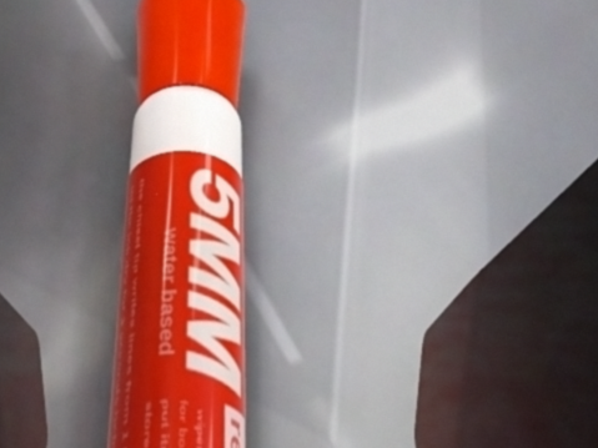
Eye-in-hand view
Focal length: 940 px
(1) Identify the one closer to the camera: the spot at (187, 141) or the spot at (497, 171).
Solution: The spot at (187, 141)
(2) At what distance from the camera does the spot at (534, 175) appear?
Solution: 181 millimeters
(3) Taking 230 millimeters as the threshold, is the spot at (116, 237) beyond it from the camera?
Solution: No
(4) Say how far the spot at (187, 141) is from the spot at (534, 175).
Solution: 76 millimeters
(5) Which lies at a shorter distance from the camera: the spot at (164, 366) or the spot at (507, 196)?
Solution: The spot at (164, 366)
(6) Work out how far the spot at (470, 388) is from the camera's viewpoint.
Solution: 67 millimeters
